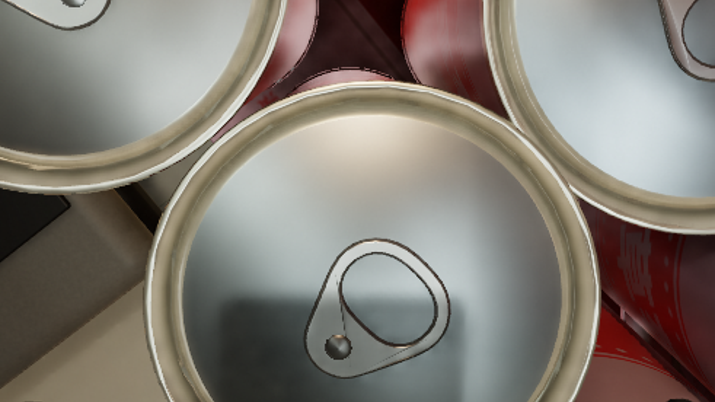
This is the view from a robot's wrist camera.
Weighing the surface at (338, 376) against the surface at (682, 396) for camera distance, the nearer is the surface at (338, 376).
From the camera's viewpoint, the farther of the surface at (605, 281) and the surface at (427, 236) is the surface at (605, 281).
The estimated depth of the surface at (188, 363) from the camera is 142 mm.
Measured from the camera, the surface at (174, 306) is 142 mm away.
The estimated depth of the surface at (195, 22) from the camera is 130 mm.
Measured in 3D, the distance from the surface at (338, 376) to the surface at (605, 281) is 135 mm.
